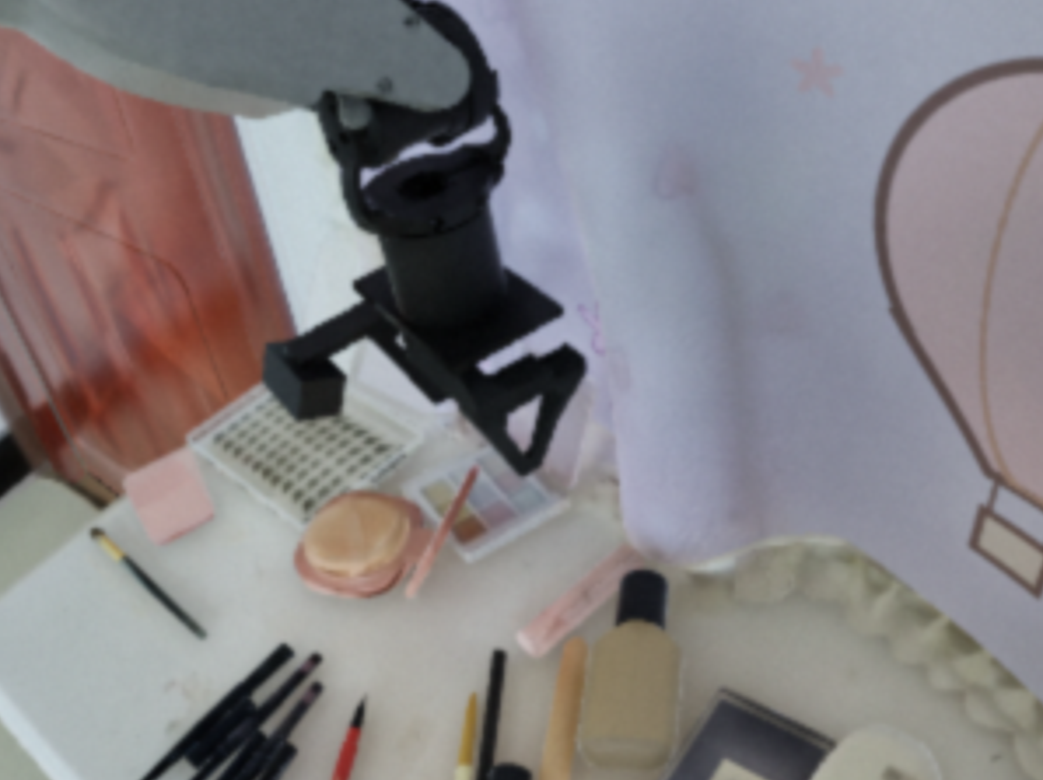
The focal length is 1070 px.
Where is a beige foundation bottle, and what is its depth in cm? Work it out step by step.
Pixel: (628, 722)
Endpoints: (584, 692), (678, 700)
Size in pixels = sqrt((678 - 584)^2 + (700 - 692)^2) = 94 px
Real size ≈ 4.6 cm
Distance = focal length * real size / size in pixels = 1070 * 4.6 / 94 = 52.4 cm
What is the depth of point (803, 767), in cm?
47.4
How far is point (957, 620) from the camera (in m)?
0.483
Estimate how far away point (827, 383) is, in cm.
46.2
